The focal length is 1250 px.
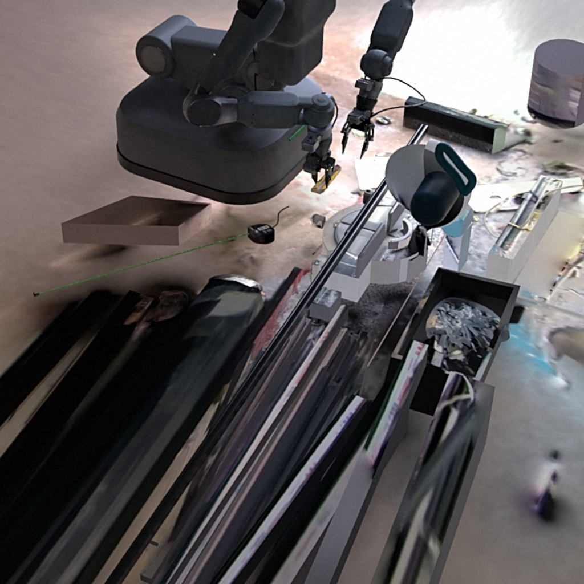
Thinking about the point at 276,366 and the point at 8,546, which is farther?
the point at 276,366

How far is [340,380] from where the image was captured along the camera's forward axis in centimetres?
333.2

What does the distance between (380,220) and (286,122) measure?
1.415 feet

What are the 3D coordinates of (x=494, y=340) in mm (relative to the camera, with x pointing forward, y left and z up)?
(3322, -538, -129)

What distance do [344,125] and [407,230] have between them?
452mm

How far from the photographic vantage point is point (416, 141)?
414.6 cm

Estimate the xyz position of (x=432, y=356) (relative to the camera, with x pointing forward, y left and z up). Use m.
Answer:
(3.347, -0.374, -0.173)

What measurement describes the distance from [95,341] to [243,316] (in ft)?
1.385

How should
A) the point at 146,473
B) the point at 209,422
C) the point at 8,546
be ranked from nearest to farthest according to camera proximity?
the point at 8,546 < the point at 146,473 < the point at 209,422

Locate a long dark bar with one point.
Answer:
(259, 439)

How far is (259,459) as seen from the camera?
122.60 inches

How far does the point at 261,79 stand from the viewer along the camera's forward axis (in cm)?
390.4

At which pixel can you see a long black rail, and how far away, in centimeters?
[266,361], 333.1 centimeters

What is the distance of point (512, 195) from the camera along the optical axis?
414.0cm

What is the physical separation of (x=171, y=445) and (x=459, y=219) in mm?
1125

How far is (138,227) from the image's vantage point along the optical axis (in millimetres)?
3866

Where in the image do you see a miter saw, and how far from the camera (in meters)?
(382,247), 3.756 meters

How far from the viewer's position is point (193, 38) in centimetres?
402.8

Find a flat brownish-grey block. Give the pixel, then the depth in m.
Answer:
[150, 226], 3.864 m

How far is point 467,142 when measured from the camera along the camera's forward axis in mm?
4387

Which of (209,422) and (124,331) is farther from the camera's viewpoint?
(124,331)
